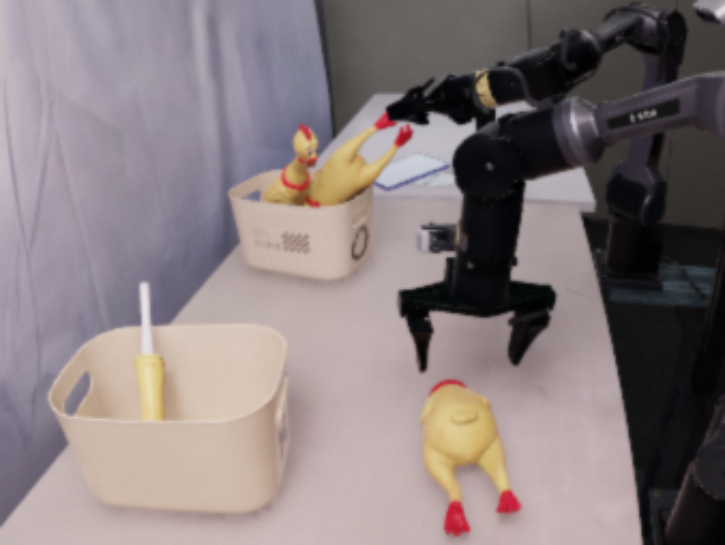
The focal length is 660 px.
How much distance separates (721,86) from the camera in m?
0.407

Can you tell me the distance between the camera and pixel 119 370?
0.761 meters

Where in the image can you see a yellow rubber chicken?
(449, 436)

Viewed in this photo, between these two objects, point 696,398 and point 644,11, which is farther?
point 696,398

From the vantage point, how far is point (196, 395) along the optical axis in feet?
2.565

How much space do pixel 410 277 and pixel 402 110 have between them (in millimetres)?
323

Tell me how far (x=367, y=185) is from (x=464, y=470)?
59.2 cm

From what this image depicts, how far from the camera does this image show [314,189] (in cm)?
116.0

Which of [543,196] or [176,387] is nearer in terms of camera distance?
[176,387]

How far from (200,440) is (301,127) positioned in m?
0.550

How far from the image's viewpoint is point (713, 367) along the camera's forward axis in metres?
0.824

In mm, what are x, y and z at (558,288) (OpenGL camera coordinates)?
(337, -23, -1100)

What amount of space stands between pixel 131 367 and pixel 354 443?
0.947 ft

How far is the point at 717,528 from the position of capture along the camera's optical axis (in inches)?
20.32

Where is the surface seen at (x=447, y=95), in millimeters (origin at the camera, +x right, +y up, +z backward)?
(126, 253, -924)

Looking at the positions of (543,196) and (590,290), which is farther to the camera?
(543,196)

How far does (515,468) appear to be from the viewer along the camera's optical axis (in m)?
0.720

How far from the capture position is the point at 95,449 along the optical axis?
0.615m
